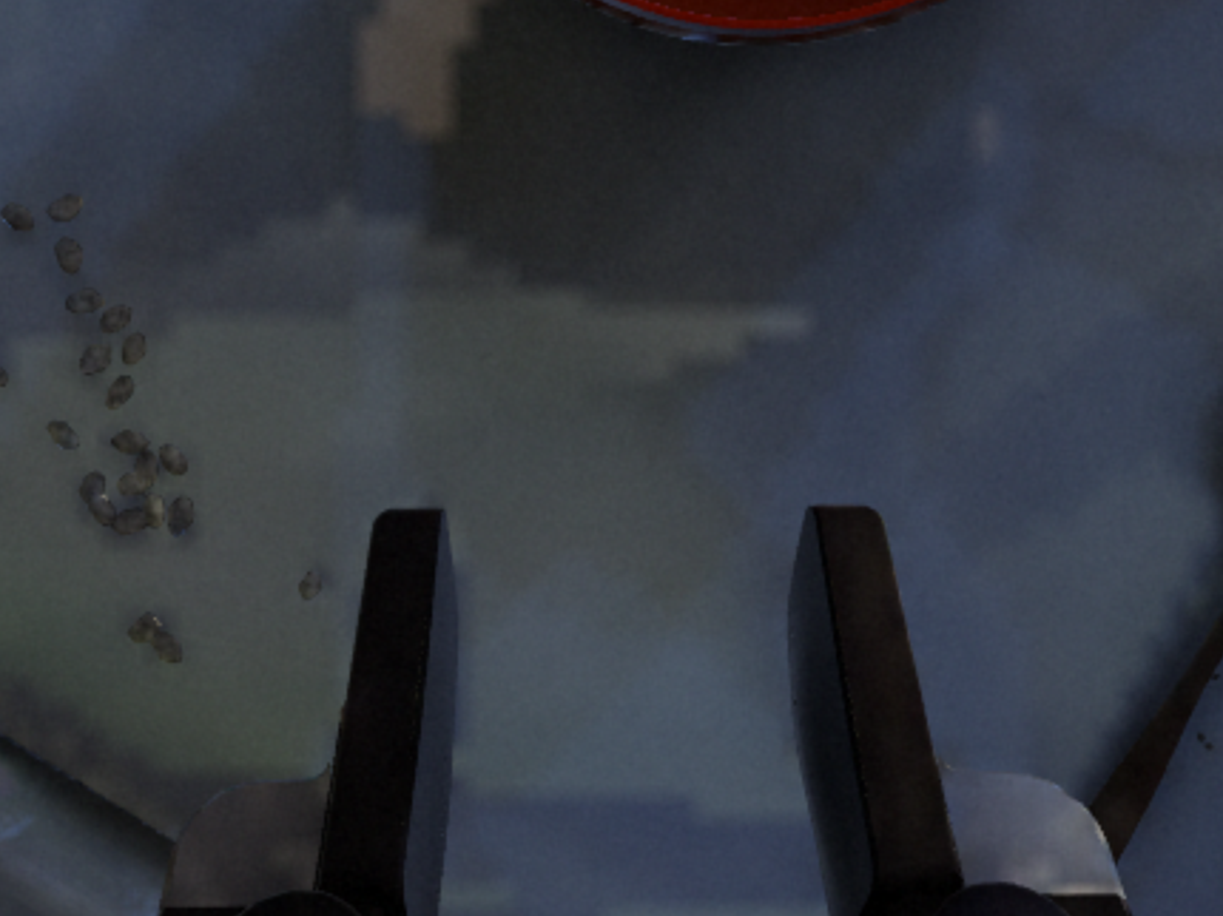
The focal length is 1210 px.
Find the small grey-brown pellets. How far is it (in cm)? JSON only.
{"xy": [100, 507], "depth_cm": 27.7}
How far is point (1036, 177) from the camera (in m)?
0.244
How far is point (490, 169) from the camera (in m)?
0.254
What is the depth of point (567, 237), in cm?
25.5
